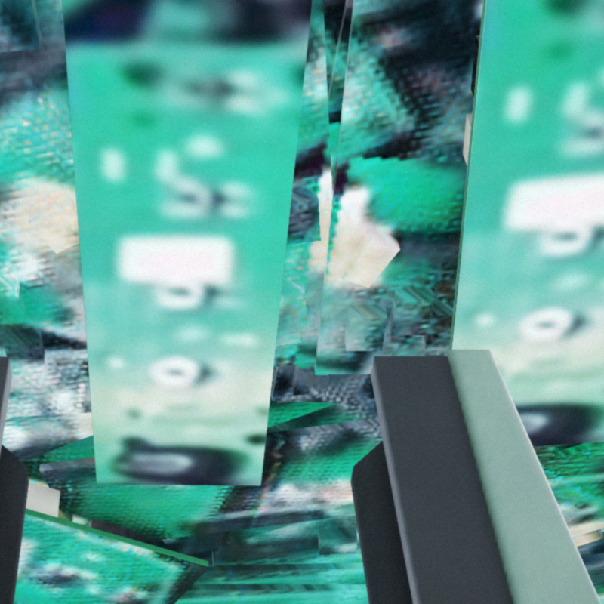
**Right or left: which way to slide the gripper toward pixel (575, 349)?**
right

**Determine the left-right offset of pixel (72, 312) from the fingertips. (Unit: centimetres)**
1.6 left

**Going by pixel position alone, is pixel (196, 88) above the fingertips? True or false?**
True.

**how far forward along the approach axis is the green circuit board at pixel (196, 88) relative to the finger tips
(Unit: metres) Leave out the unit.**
0.025

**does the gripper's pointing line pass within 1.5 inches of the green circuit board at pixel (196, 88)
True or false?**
True.

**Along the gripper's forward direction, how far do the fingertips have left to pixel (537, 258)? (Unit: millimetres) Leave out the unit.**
25

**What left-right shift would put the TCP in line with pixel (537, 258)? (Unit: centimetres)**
4.4 right

